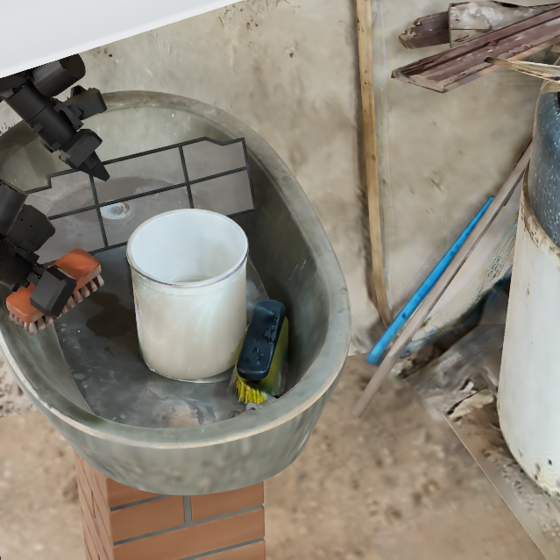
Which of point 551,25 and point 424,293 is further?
point 424,293

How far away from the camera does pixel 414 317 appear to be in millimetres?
3927

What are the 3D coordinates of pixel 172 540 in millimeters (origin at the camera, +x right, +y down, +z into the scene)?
(-176, 425, 3311)

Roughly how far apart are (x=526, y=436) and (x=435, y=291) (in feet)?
1.090

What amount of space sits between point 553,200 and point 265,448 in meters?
0.862

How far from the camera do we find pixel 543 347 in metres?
3.621

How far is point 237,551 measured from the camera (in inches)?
133.14

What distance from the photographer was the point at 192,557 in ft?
11.019

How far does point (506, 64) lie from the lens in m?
3.346

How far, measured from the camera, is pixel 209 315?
9.666 feet

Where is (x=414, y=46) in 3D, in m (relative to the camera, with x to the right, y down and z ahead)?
(0.234, -0.404, 3.516)

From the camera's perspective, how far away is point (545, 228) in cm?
350.2

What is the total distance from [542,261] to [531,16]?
42.4 cm

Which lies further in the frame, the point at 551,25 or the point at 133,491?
the point at 551,25

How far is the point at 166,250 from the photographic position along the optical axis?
10.036ft

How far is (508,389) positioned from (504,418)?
0.085 m

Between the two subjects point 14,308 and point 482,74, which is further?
point 482,74

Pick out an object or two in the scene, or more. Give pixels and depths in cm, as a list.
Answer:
- wooden pole (375,223): 384.2 cm
- broken wooden plank (420,28): 350.5 cm
- beige stick (357,410): 396.7 cm
- yellow bristle scrub brush (266,356): 298.5 cm
- white plastic bucket (163,254): 306.1 cm
